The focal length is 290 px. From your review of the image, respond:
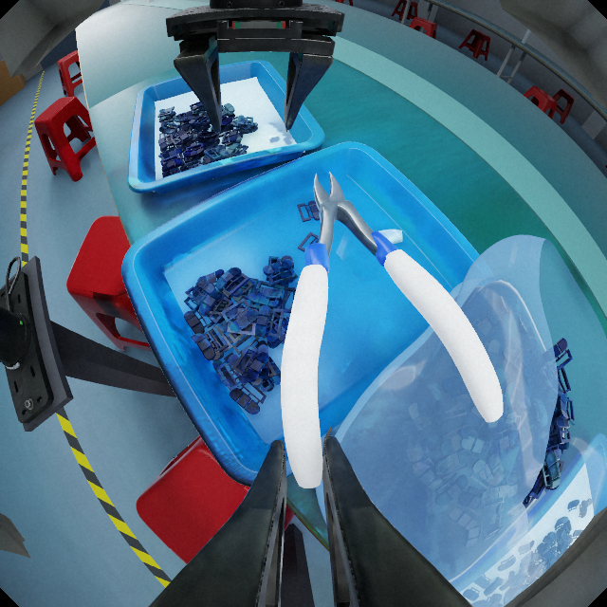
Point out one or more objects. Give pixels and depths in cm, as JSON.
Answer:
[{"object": "blue tray", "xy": [137, 164], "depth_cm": 29.6}, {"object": "white handled cutting pliers", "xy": [467, 351], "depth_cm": 9.7}]

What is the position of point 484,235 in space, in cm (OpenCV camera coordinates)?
(25.5, -9.6, 34.1)

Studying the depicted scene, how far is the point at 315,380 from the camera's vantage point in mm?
96

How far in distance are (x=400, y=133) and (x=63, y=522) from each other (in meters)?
1.710

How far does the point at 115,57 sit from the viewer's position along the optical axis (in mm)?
562

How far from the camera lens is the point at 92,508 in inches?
27.53

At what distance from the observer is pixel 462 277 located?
0.948ft

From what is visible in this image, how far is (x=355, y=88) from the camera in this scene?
0.459m

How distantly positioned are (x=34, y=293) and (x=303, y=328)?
39.2cm

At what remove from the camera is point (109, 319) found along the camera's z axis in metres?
0.862

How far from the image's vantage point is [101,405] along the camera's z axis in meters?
0.861

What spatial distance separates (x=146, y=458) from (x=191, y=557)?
21.68 inches

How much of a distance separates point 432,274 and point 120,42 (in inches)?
55.26

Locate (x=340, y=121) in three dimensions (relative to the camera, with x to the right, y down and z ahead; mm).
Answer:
(60, -300, 405)

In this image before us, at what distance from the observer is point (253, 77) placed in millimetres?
439

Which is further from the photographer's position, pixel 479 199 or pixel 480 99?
pixel 480 99

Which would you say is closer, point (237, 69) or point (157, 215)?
point (157, 215)

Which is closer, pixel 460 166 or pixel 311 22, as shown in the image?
pixel 311 22
